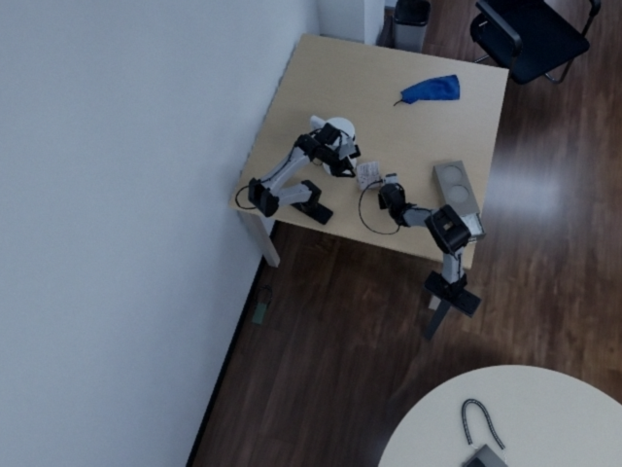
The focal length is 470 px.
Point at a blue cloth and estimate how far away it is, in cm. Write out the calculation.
Position in the image: (441, 89)
Edge pixels: (400, 92), (459, 87)
Size in the image = sqrt((459 - 400)^2 + (92 - 87)^2) = 59 px
Real size ≈ 27.1 cm
Depth = focal length * real size / size in the image = 470 * 27.1 / 59 = 215.9 cm
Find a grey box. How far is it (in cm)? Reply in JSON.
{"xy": [457, 189], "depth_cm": 185.5}
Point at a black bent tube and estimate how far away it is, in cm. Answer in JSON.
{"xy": [502, 448], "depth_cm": 151.8}
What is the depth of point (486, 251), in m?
2.605
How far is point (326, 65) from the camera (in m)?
2.250
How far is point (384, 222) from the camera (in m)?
1.890
